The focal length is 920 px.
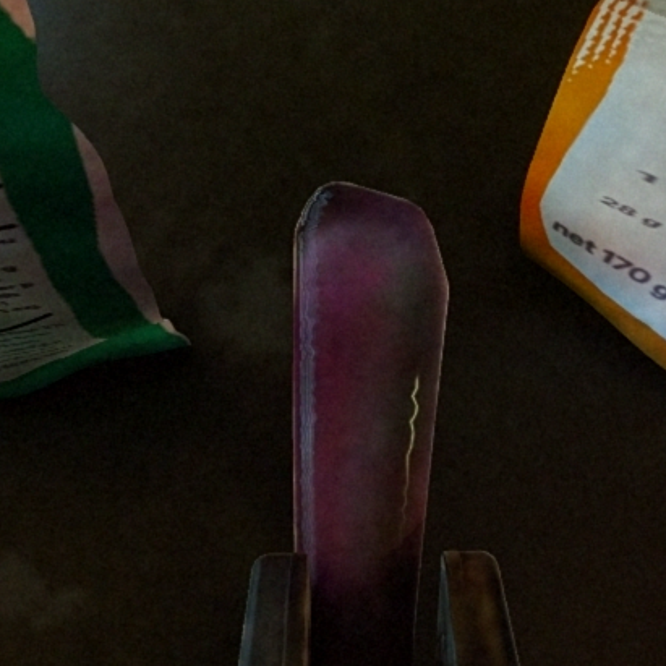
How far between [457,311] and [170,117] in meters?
0.099

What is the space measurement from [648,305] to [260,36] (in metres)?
0.136

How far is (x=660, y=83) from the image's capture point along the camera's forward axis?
157mm

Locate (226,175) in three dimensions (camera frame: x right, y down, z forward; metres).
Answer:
(-0.030, -0.044, 0.257)

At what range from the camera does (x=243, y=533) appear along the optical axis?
23.0 cm

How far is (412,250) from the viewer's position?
13.9cm

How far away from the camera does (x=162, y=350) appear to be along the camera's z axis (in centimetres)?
24.1

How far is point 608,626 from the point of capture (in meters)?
0.226

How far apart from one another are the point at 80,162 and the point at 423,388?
0.184 ft

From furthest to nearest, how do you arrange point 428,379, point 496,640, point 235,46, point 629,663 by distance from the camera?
1. point 235,46
2. point 629,663
3. point 428,379
4. point 496,640

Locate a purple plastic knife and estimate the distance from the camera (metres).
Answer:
(383,264), 0.138 metres

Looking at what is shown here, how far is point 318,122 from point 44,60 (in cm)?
8.2

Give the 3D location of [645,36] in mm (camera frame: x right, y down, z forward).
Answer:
(51, -49, 149)

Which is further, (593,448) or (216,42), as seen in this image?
(216,42)

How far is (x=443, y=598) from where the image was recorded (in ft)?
0.393

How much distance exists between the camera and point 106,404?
0.238 meters

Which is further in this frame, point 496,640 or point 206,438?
point 206,438

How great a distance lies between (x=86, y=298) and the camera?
16.6 cm
